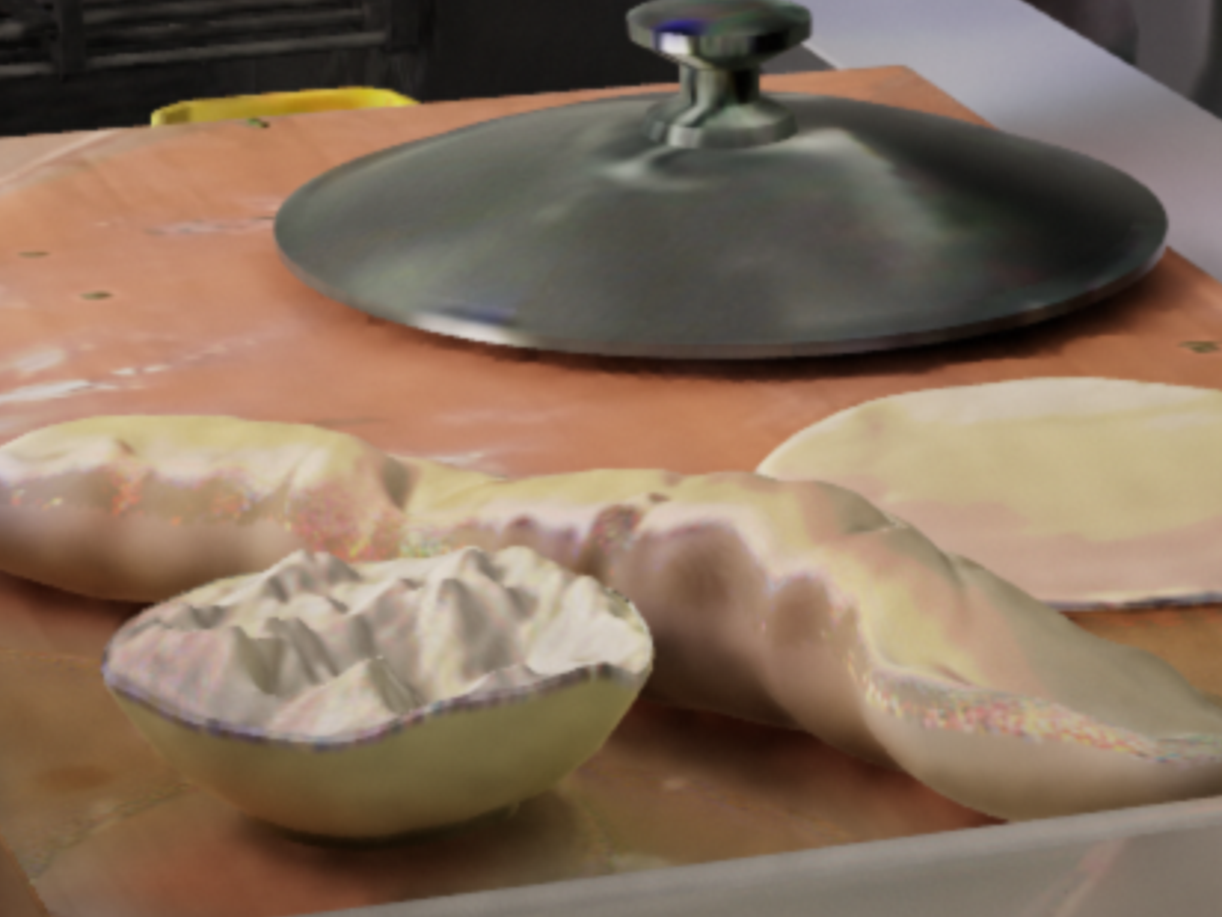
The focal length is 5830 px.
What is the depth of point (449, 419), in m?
1.478
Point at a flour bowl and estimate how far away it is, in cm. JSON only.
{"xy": [392, 767], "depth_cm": 117.3}
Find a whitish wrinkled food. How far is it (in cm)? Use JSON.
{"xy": [283, 660], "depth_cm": 120.6}
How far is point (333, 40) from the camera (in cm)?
225.4
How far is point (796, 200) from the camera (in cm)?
155.3
